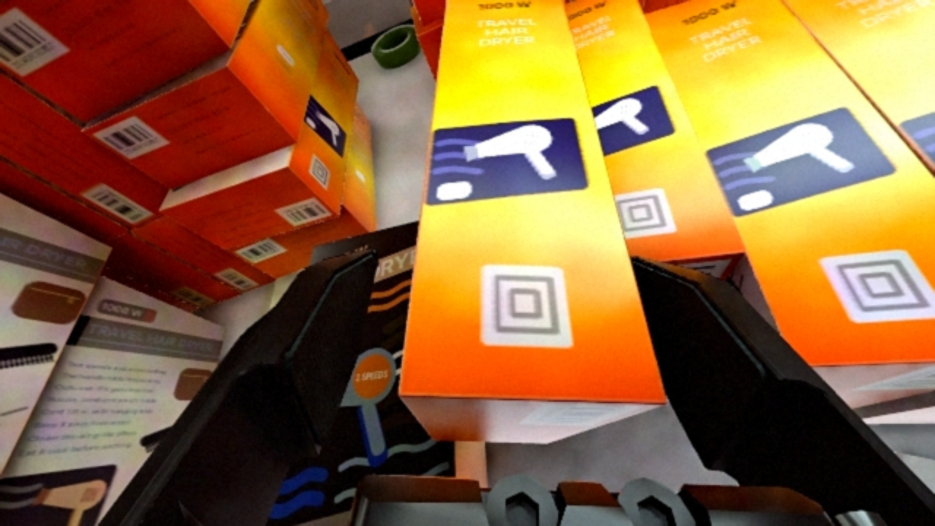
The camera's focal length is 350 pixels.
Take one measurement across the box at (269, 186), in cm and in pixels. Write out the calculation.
Actual span ≈ 18.4 cm
Edges: (214, 243), (356, 97)
Span in pixels = sqrt((356 - 214)^2 + (243 - 97)^2) = 204 px
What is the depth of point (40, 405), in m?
0.210
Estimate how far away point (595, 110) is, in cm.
16.0
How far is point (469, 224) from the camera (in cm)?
9.2
